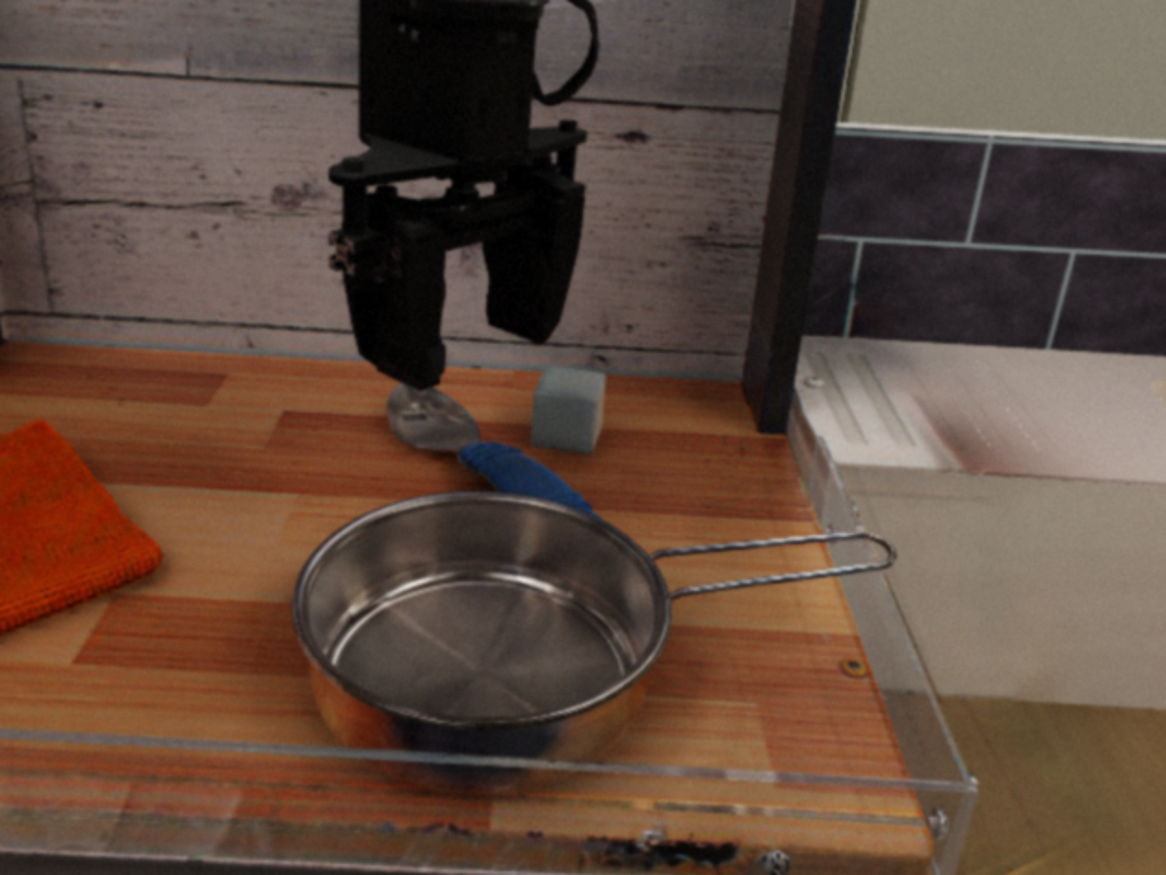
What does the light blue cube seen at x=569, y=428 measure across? 1.1 in
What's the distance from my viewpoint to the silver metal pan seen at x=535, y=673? 11.8 in
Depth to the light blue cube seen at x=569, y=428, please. 16.1 in
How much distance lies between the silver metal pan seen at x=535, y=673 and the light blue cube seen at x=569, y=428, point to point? 5.0 in
